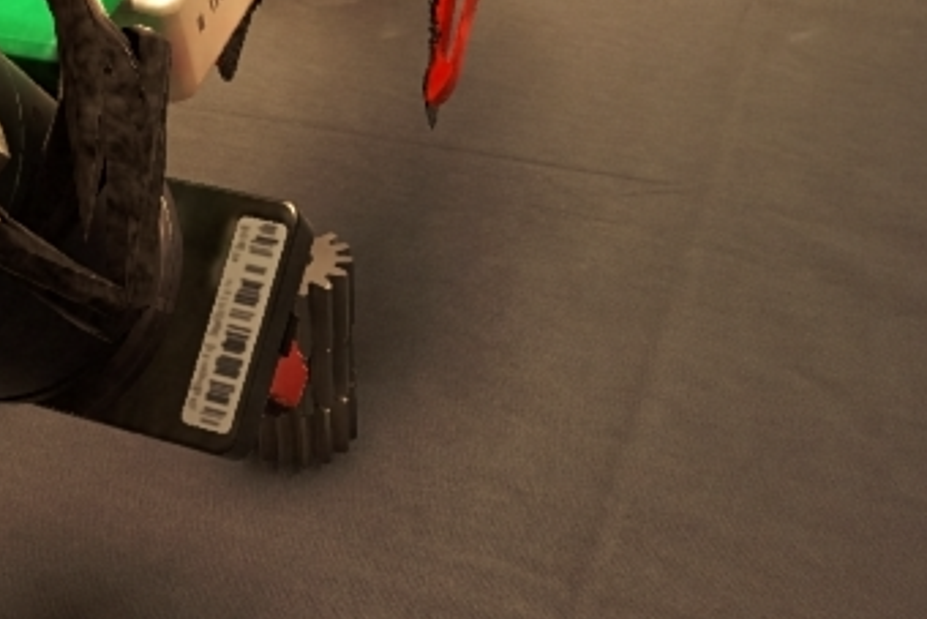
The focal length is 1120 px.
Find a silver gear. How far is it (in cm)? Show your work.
Location: (293, 443)
Endpoints: (259, 456), (356, 411)
Size in the image = √((356 - 259)² + (456 - 411)²) = 107 px
Physical size ≈ 3.9 cm
Distance from the camera = focal length · physical size / size in the image = 1120 · 3.9 / 107 = 40.8 cm
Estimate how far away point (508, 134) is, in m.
0.587
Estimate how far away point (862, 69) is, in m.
0.631
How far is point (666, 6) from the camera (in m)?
0.704
